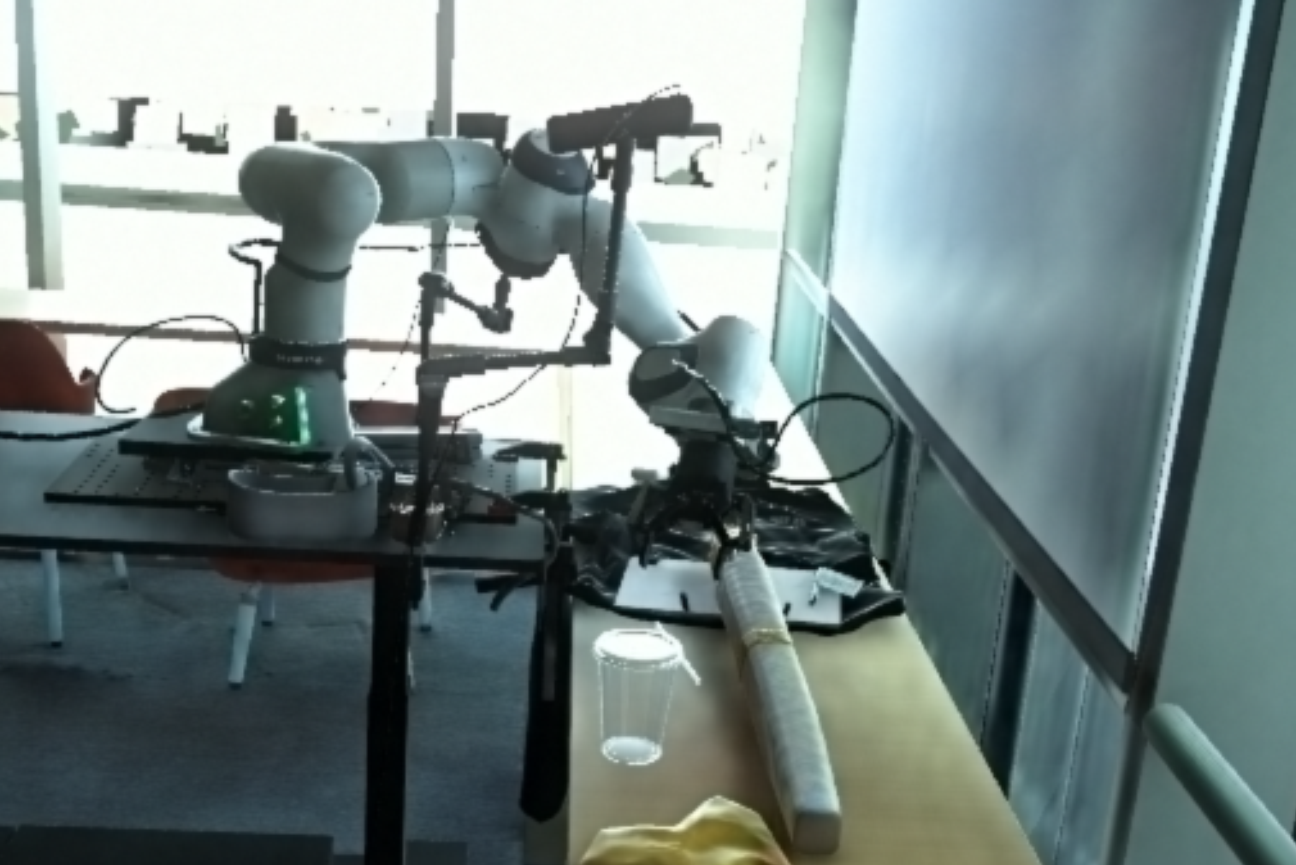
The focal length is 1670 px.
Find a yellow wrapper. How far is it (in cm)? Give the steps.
Pixel: (722, 832)
Opposite edges: (609, 829), (784, 857)
Span in the image = sqrt((784 - 609)**2 + (857 - 829)**2) = 177 px
Real span ~ 16.9 cm
Distance from the camera = focal length * real span / span in the image = 1670 * 16.9 / 177 = 159.5 cm
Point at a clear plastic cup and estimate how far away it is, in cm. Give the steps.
Pixel: (635, 732)
Opposite edges: (601, 711), (666, 715)
Span in the image = sqrt((666 - 601)**2 + (715 - 711)**2) = 65 px
Real span ~ 6.9 cm
Distance from the camera = focal length * real span / span in the image = 1670 * 6.9 / 65 = 177.3 cm
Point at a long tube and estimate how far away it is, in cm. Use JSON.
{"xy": [742, 619], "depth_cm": 204.0}
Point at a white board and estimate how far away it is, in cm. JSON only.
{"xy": [694, 581], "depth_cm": 228.4}
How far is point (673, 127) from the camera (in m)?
1.975
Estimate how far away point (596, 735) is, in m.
1.825
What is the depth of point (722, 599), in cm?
215.4
